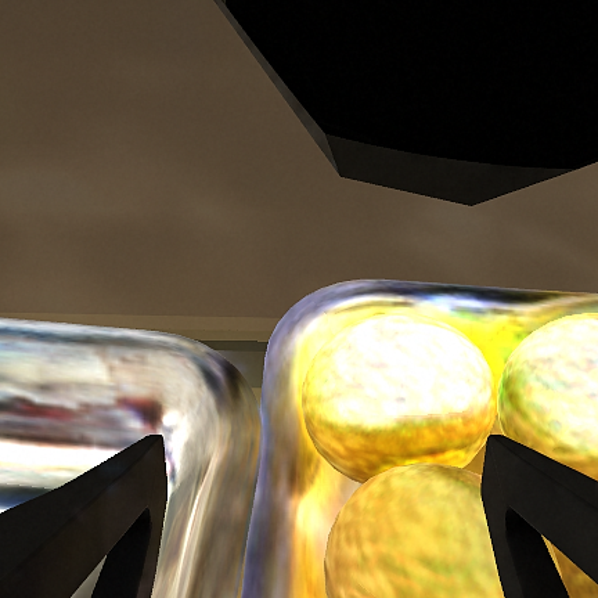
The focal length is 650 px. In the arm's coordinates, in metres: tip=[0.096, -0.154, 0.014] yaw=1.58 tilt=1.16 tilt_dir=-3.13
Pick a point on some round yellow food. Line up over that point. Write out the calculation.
Round yellow food: at (442, 384)
Going straight down, the gripper lands at: (317, 578)
Error right in the picture ≈ 0.033 m
Error up in the picture ≈ 0.039 m
Picture right, in the arm's axes = (cos(yaw), sin(yaw)) = (cos(1.58), sin(1.58)) = (-0.009, 1.000)
Picture up, in the arm's axes = (-sin(yaw), cos(yaw)) = (-1.000, -0.009)
Move = error right × picture right + error up × picture up = 0.033 × (-0.009, 1.000) + 0.039 × (-1.000, -0.009) = (-0.039, 0.033) m
New position = tip + move = (0.096, -0.154) + (-0.039, 0.033) = (0.057, -0.121) m
Length of the move = √((-0.039)² + 0.033²) = 0.051 m
Lined up to begin with (within 0.02 m)? 0.051 ≥ 0.02, so no
